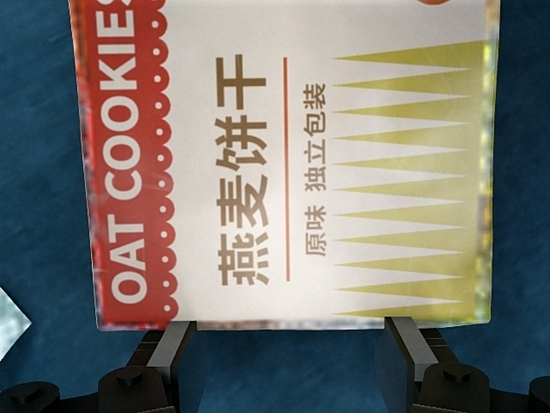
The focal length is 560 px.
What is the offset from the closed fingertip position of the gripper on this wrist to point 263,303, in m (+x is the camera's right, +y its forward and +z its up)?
(-0.007, -0.011, 0.013)

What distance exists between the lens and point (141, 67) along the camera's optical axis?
0.133 m

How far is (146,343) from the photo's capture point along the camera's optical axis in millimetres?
138

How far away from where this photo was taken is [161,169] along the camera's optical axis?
13.6cm

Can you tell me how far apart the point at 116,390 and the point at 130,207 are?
46 mm

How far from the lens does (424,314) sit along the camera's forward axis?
5.53 inches

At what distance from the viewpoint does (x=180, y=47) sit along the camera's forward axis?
0.133m

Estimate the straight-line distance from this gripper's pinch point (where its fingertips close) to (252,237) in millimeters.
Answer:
34

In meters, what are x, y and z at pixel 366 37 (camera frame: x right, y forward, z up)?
(0.021, 0.132, 0.040)

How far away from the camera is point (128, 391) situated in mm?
106

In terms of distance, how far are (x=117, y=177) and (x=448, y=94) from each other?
0.081 meters

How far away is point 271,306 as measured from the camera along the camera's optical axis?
0.141 meters

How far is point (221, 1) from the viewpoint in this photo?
0.131 metres

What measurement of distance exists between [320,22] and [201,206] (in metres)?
0.052

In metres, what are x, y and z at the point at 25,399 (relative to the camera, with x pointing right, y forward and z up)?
(-0.045, 0.102, -0.035)

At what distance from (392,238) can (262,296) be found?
1.38 inches

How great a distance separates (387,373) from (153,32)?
10.0 centimetres

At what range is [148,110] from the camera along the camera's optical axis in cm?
13.4

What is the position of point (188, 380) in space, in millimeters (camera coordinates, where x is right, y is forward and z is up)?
(-20, 129, -40)

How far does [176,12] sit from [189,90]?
0.060ft

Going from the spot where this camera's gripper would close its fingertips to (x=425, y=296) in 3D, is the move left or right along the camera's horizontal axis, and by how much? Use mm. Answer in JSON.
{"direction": "right", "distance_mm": 33}
